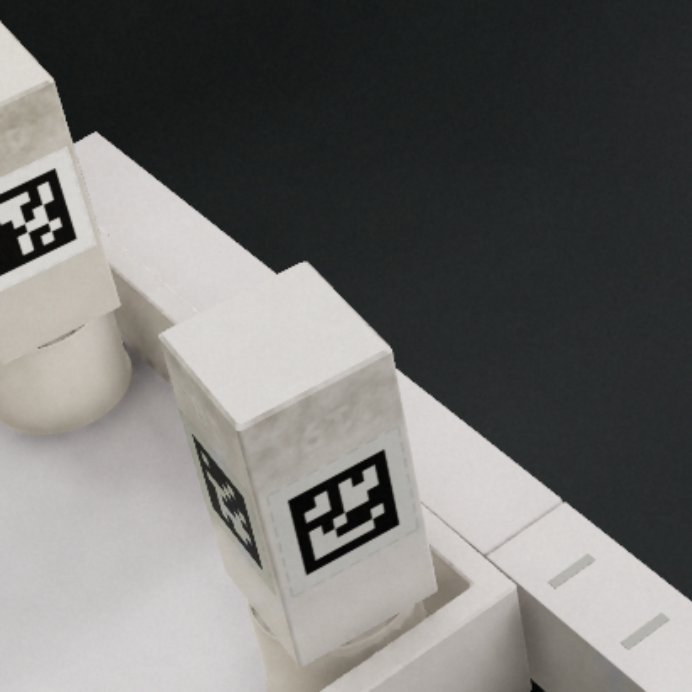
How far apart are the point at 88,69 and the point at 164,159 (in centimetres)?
5.1

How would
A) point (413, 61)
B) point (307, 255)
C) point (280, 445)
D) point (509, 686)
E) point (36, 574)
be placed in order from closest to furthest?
1. point (280, 445)
2. point (509, 686)
3. point (36, 574)
4. point (307, 255)
5. point (413, 61)

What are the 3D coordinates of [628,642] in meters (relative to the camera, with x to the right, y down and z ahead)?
(0.051, 0.053, 0.395)

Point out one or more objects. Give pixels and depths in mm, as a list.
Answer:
- white rectangular block (285, 418): 361 mm

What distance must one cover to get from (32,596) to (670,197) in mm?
183

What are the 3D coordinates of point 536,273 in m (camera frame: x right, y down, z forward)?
(0.045, -0.017, 0.516)

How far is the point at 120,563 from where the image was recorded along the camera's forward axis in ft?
1.506

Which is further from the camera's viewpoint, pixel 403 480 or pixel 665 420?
pixel 665 420

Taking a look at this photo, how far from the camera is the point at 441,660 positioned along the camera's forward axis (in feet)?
1.323

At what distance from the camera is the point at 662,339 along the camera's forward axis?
0.494 metres

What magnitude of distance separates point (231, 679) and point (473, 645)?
0.053 metres

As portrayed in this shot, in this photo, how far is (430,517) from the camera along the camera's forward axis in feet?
1.383

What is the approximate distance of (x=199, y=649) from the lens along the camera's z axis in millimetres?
439

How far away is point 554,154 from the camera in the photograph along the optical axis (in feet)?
1.796

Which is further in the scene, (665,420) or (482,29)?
(482,29)

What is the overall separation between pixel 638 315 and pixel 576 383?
0.025m

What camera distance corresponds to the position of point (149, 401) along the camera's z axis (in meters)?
0.494

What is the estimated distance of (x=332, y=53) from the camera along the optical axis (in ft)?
1.948
